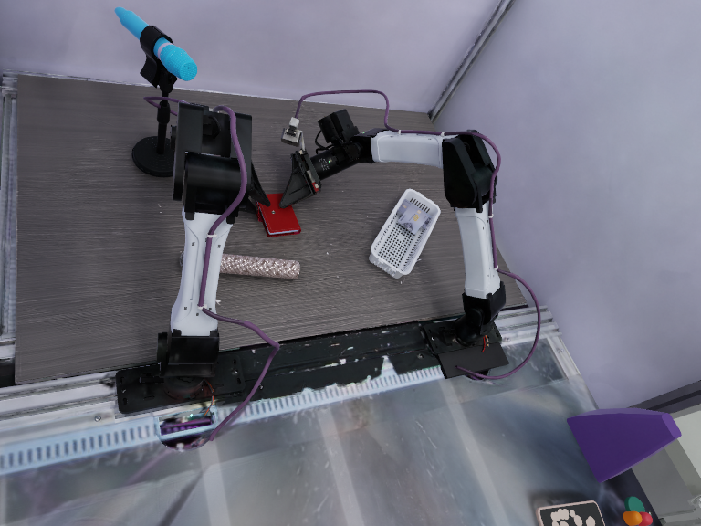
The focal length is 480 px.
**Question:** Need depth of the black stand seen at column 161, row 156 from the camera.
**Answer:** 102.9 cm.

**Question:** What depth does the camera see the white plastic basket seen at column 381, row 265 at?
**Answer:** 109.7 cm.

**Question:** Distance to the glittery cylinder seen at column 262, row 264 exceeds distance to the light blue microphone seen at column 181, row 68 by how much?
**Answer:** 14.1 cm.

